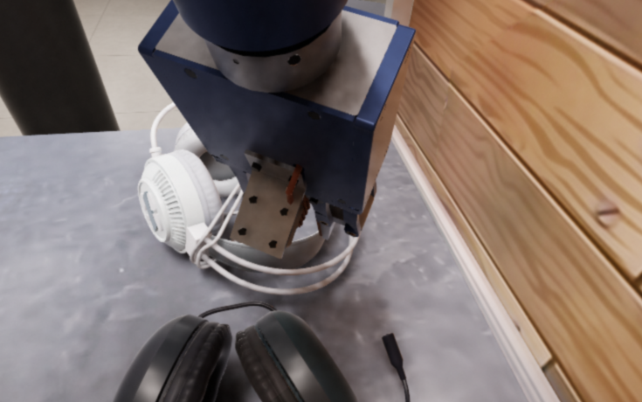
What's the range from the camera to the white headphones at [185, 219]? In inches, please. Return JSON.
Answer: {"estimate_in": 13.9}
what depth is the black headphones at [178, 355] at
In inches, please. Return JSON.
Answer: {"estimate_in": 9.3}
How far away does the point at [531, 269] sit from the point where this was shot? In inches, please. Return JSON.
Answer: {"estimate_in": 15.7}
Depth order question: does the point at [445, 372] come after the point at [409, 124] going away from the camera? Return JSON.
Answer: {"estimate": false}
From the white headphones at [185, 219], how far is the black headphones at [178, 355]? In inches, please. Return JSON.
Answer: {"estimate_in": 5.7}
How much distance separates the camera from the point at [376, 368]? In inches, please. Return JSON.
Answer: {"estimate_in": 13.6}
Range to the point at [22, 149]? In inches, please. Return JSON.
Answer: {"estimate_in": 20.3}
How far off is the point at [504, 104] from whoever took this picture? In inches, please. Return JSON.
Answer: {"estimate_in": 16.0}
